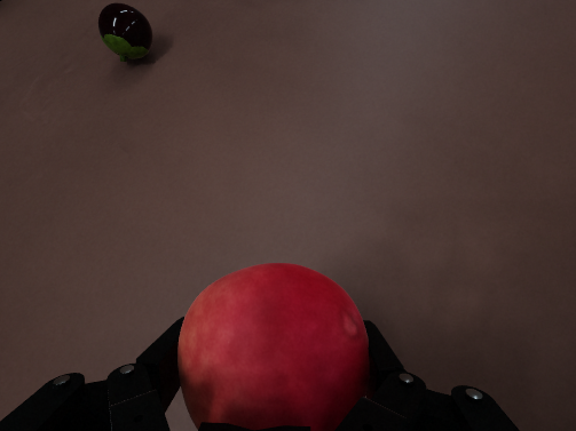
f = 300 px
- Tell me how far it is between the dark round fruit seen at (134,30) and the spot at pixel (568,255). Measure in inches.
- 19.3 inches
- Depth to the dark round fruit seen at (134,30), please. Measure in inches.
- 14.0 inches
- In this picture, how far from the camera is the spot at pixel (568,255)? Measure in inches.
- 9.3 inches
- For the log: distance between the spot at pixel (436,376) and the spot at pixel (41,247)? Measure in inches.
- 14.4 inches
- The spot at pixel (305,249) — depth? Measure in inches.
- 10.3 inches
